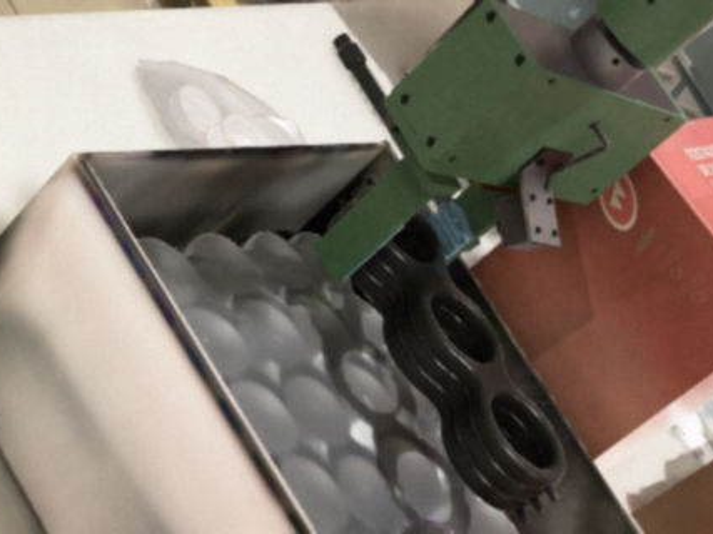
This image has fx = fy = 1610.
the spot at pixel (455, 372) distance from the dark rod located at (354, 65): 499 millimeters
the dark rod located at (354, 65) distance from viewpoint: 1229 millimeters
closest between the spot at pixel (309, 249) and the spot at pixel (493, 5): the spot at pixel (493, 5)
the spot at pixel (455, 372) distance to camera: 776 millimeters
